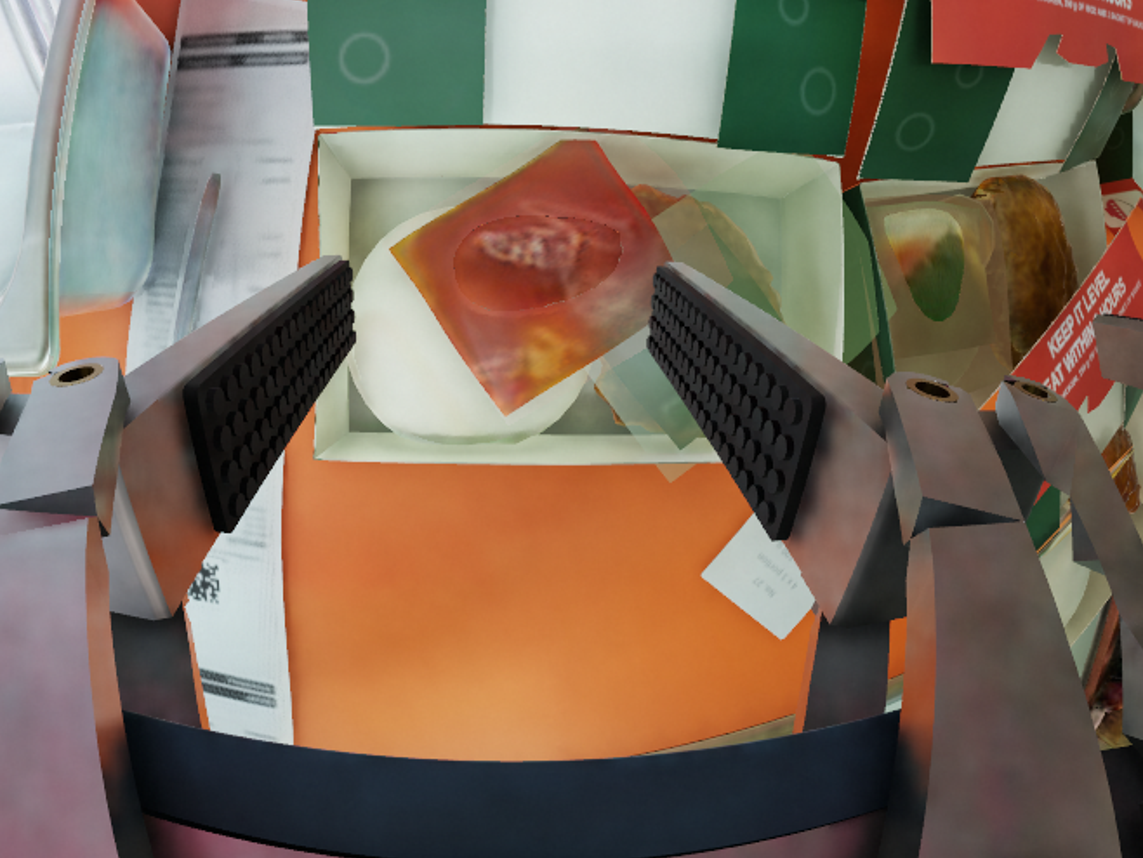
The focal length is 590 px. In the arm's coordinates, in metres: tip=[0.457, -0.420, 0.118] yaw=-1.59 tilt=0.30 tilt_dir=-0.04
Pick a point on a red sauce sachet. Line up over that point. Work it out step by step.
Red sauce sachet: pixel (561, 311)
Spot straight below the gripper: (499, 304)
Gap right in the picture ~ 0.019 m
Gap up in the picture ~ -0.002 m
Picture right, in the arm's axes = (cos(yaw), sin(yaw)) = (cos(-1.59), sin(-1.59)) = (-0.019, -1.000)
Picture up, in the arm's axes = (-sin(yaw), cos(yaw)) = (1.000, -0.019)
Move = gap right * picture right + gap up * picture up = 0.019 * (-0.019, -1.000) + (-0.002) * (1.000, -0.019) = (-0.002, -0.019) m
Target = tip + move = (0.457, -0.420) + (-0.002, -0.019) = (0.455, -0.439) m
Length of the move = sqrt((-0.002)**2 + (-0.019)**2) = 0.019 m
Lined up before moving (within 0.02 m)? 0.019 < 0.02, so yes
